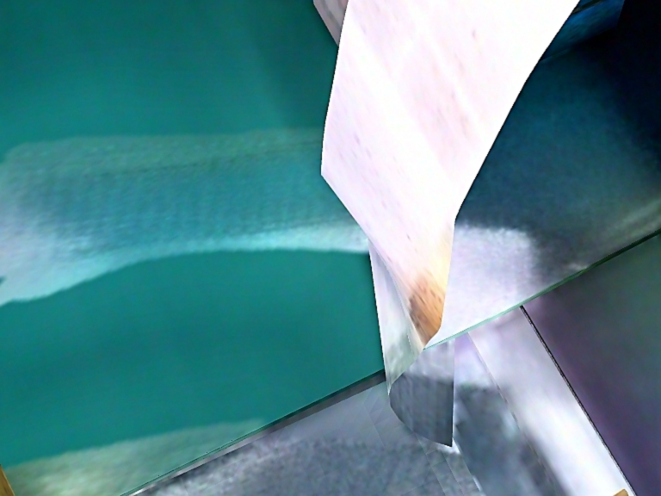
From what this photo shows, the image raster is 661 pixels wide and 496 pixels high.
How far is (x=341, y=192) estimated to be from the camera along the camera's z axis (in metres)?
0.53

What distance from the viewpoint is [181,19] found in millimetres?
720

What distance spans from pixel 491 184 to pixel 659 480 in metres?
0.20

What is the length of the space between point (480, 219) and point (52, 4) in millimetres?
327

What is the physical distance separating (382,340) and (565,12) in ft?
1.03

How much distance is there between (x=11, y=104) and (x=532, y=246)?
0.35 metres

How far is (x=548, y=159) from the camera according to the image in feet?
2.20

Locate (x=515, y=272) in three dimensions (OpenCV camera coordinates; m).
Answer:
(0.111, 0.015, 0.643)

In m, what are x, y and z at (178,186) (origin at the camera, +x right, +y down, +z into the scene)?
(-0.096, -0.039, 0.674)

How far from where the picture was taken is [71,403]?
2.053 feet

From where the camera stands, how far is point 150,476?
608 mm

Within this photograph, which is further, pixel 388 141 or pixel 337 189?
pixel 337 189

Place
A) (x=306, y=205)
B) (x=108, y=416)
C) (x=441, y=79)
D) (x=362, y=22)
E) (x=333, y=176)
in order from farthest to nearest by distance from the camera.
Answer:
(x=306, y=205) > (x=108, y=416) > (x=333, y=176) > (x=362, y=22) > (x=441, y=79)

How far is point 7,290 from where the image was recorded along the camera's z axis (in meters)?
0.65

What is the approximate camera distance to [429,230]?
46.1 centimetres

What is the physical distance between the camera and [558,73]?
691mm

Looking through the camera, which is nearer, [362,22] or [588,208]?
[362,22]

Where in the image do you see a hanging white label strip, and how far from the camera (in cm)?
[425, 149], 42.6 cm
